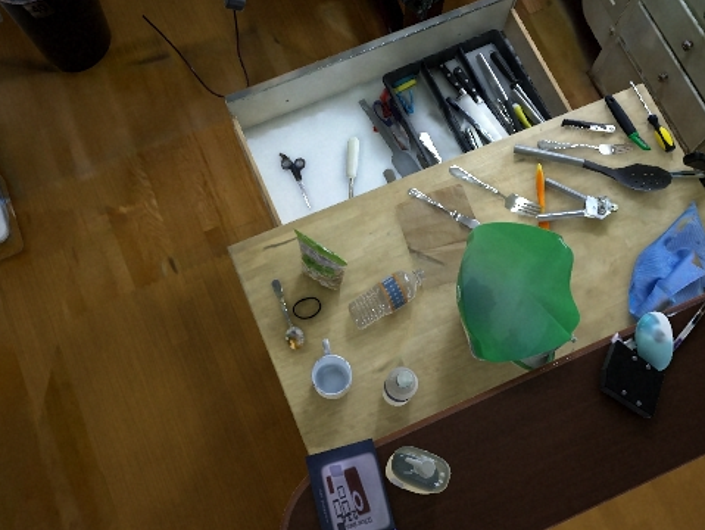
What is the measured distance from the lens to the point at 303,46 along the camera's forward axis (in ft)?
9.571

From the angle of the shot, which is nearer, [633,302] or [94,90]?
[633,302]

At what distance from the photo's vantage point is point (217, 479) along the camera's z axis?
2.478 m

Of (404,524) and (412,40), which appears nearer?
(404,524)

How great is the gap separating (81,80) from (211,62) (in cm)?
47.5

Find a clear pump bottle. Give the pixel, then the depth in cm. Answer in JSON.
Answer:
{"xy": [406, 471], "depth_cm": 127.5}

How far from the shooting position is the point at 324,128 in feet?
6.731

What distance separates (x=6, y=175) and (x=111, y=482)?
3.716ft

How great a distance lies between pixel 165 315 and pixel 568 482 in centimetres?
156.3

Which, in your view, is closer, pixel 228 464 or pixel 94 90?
pixel 228 464

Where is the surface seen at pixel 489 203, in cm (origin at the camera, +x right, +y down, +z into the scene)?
(30.9, -13.8, 179.1)

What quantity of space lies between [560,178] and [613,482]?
2.262 feet

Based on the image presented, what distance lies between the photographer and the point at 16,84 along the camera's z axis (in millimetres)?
2864

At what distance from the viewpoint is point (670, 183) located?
5.773 ft

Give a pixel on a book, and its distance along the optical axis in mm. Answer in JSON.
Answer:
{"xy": [359, 492], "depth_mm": 1454}

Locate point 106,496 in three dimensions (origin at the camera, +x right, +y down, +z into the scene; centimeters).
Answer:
(-76.8, 72.4, 246.0)

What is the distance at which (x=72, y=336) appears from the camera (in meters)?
2.603

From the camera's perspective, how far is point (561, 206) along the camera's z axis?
1.791 metres

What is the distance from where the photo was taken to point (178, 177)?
276.6 cm
